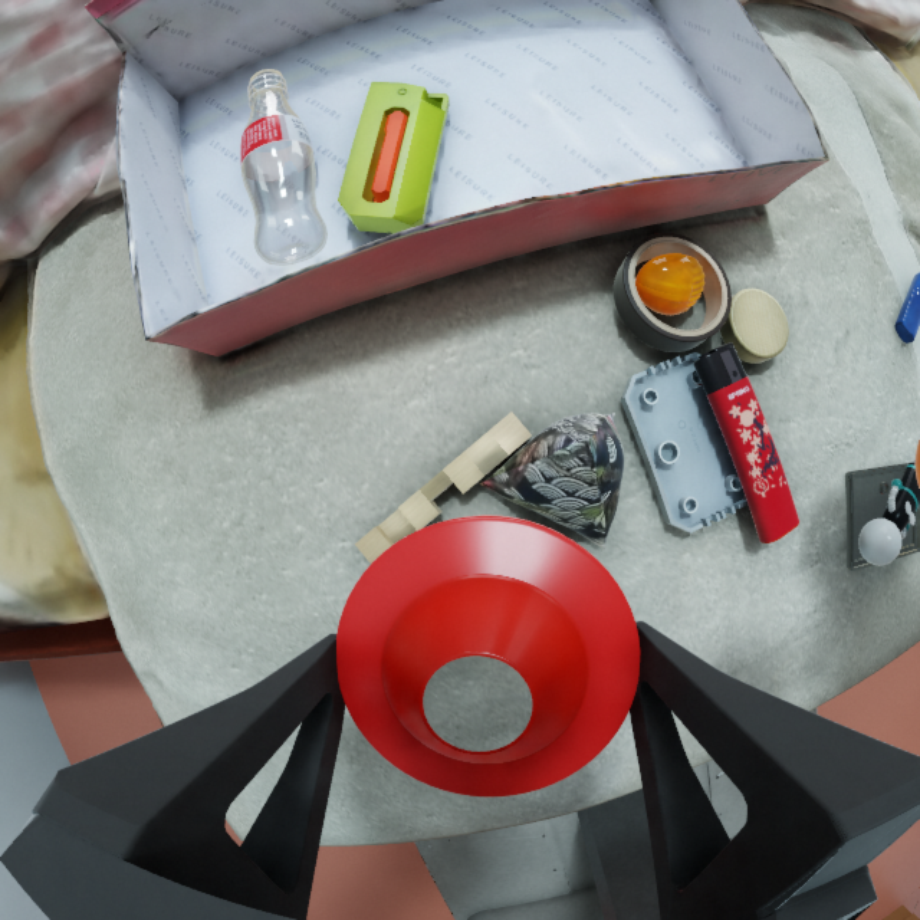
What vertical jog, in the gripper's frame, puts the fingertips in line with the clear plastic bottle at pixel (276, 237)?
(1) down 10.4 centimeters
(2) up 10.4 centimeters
2
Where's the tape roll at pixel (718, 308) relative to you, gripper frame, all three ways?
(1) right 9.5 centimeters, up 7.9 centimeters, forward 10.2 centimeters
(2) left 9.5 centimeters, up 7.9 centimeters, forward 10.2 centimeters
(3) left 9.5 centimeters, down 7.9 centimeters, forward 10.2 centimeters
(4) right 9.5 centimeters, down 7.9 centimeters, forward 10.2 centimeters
1
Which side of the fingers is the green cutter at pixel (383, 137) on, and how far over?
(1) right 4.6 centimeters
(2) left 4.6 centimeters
2
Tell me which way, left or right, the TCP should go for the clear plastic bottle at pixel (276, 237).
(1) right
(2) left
2
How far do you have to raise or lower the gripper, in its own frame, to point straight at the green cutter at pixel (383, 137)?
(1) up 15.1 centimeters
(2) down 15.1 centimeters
1
